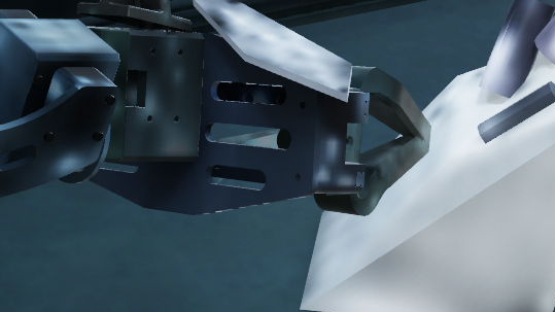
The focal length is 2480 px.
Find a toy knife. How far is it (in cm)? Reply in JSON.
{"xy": [514, 55], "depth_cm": 107.2}
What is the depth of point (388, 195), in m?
1.10
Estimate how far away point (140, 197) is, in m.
0.91
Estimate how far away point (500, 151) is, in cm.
104.9
